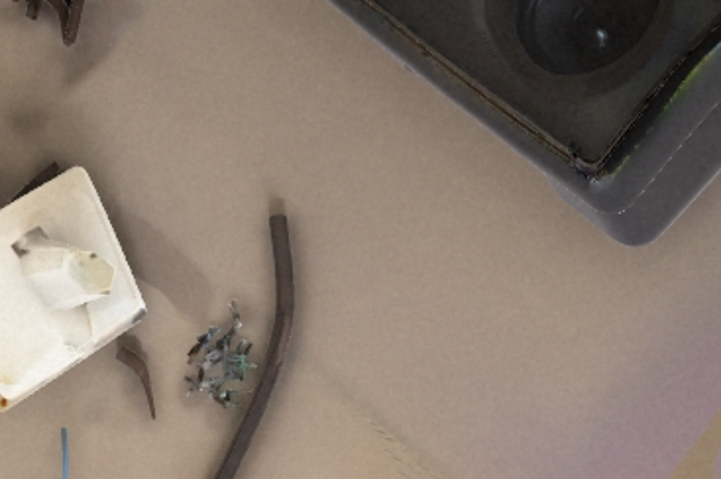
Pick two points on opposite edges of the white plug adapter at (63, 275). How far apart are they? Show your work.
Real size: about 3.3 cm
Opposite edges: (55, 308), (71, 245)
Size in pixels = sqrt((71 - 55)^2 + (308 - 245)^2) = 65 px
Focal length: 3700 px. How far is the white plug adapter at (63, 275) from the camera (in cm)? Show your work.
Distance from the camera = focal length * real size / size in pixels = 3700 * 3.3 / 65 = 187.8 cm
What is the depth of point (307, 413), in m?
1.785
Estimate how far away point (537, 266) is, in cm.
176.9
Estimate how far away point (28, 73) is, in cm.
188.5
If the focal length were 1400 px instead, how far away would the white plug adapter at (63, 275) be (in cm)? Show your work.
Distance from the camera = focal length * real size / size in pixels = 1400 * 3.3 / 65 = 71.1 cm
